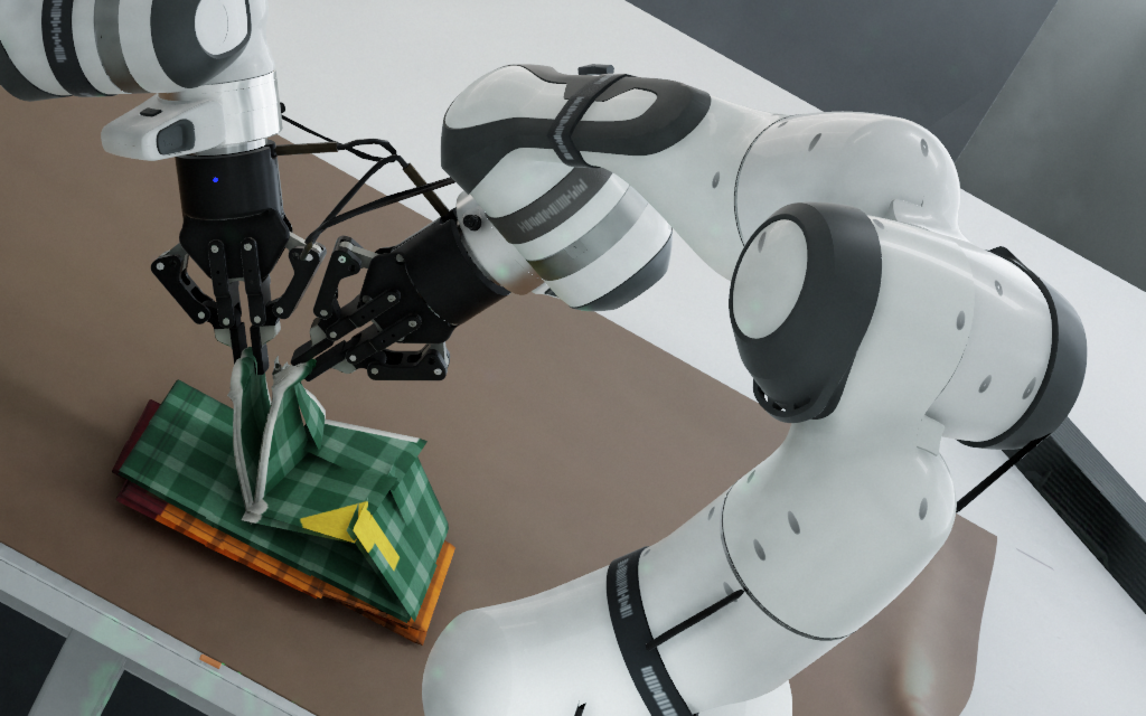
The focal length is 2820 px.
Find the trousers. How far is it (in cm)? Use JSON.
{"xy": [156, 505], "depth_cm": 207.7}
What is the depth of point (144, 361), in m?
2.259
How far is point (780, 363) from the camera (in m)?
1.536
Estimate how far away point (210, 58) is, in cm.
196.3
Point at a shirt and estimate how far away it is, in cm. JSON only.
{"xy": [321, 484], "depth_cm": 212.7}
